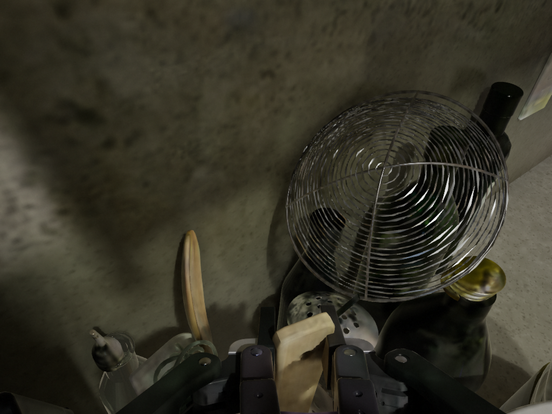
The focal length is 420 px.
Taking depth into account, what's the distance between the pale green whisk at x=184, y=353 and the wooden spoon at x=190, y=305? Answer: approx. 26 millimetres
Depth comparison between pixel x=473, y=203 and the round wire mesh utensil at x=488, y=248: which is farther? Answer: pixel x=473, y=203
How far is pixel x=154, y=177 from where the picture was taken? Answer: approx. 237 millimetres
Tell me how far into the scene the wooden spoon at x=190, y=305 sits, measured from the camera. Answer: approx. 243 millimetres
